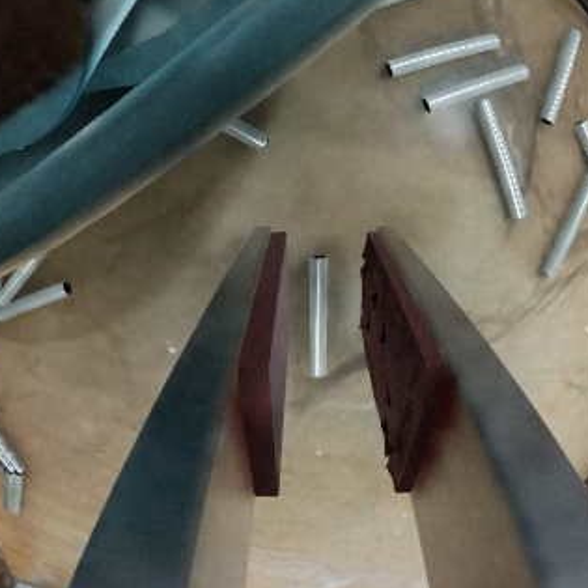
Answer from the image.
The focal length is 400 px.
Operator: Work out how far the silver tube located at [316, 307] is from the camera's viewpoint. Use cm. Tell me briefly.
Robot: In camera coordinates, the silver tube located at [316, 307] has a depth of 9.6 centimeters.
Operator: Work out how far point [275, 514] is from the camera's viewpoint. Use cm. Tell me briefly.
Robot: In camera coordinates, point [275, 514] has a depth of 12.2 centimeters.
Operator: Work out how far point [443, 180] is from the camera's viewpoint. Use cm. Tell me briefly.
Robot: In camera coordinates, point [443, 180] has a depth of 9.1 centimeters.
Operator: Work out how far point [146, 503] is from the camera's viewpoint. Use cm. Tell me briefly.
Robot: In camera coordinates, point [146, 503] has a depth of 2.2 centimeters.
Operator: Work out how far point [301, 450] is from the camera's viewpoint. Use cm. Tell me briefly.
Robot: In camera coordinates, point [301, 450] has a depth of 11.4 centimeters.
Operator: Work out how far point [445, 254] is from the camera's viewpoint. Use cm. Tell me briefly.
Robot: In camera coordinates, point [445, 254] has a depth of 9.6 centimeters.
